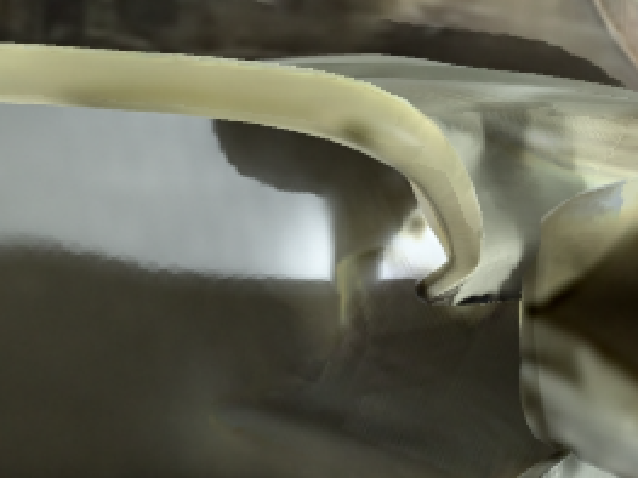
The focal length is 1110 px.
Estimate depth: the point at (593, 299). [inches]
7.4 in
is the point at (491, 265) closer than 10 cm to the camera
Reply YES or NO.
NO
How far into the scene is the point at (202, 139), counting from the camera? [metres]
0.224 m
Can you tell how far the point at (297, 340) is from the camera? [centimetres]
22.5 cm
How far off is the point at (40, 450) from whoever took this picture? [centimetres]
20.4 cm
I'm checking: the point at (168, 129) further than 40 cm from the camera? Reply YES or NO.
NO
